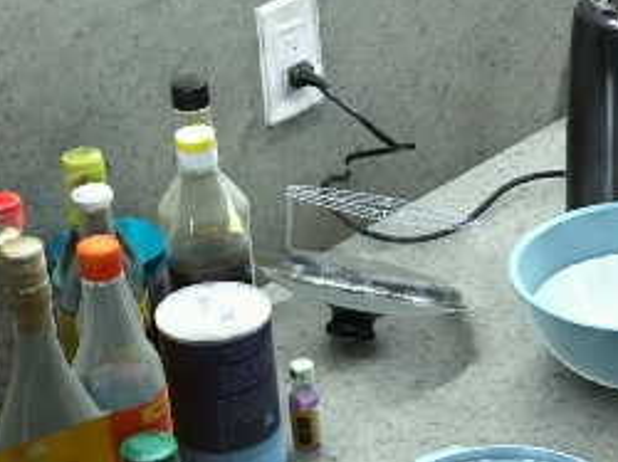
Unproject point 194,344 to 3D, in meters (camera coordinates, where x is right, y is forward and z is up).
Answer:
(-0.085, 1.582, -0.084)

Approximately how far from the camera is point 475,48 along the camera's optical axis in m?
2.06

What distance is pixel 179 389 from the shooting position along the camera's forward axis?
161.2cm

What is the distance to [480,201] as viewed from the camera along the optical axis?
2.05 metres

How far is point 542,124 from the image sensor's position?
218.1 centimetres

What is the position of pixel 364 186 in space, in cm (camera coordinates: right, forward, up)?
(5.2, 199.9, 4.2)

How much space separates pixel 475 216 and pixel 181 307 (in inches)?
18.02

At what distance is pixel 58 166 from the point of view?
1711 millimetres

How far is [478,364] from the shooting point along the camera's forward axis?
178.2cm

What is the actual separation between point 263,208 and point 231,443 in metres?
0.34

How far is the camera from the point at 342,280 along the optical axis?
5.674ft

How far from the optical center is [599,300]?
5.892ft

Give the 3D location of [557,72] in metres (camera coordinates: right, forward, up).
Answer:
(0.254, 2.175, 0.162)

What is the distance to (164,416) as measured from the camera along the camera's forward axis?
1534 millimetres

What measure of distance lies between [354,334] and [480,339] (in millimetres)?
110
